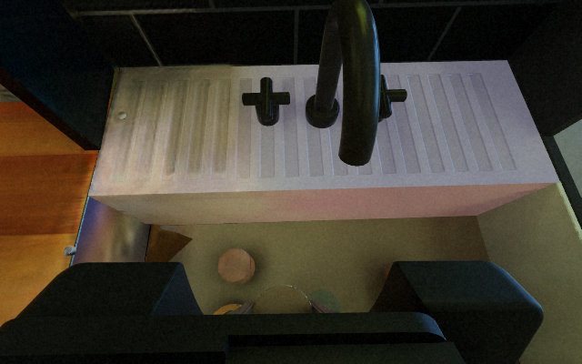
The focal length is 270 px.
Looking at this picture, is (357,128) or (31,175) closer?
(357,128)

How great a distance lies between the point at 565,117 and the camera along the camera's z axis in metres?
0.20

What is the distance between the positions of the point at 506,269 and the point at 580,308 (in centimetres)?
6.2

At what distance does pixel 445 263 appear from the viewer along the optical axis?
0.05m

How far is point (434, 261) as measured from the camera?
0.05 metres

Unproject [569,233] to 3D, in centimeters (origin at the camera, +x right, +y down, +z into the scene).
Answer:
(19.4, 3.6, 19.1)

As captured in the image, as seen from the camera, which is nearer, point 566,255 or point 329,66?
point 329,66

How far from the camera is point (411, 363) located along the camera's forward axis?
3.3cm

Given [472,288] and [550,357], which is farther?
[550,357]

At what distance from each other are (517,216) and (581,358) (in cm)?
10.2

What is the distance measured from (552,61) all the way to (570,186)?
3.65 inches

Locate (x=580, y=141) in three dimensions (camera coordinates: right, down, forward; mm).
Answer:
(883, -123, 835)

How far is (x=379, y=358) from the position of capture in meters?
0.03

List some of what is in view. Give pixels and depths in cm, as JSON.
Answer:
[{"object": "short cylinder", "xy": [234, 266], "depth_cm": 23.4}]

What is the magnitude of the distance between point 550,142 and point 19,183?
39.5 centimetres

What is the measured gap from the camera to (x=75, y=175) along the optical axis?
0.20 meters

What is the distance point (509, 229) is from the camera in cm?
24.2

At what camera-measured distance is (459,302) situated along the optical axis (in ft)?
0.13
